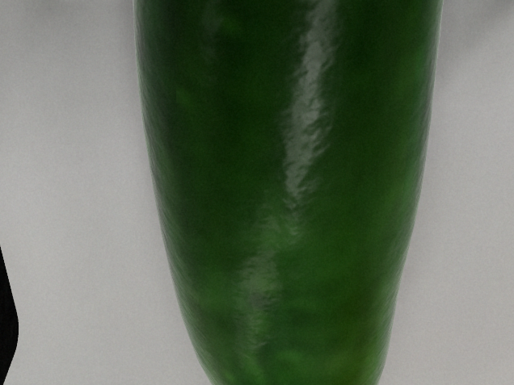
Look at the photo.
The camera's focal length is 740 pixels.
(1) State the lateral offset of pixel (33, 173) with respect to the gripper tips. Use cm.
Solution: left 5.3
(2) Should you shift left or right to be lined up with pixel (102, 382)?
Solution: left
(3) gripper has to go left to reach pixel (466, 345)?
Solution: No
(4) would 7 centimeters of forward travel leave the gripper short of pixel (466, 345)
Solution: No
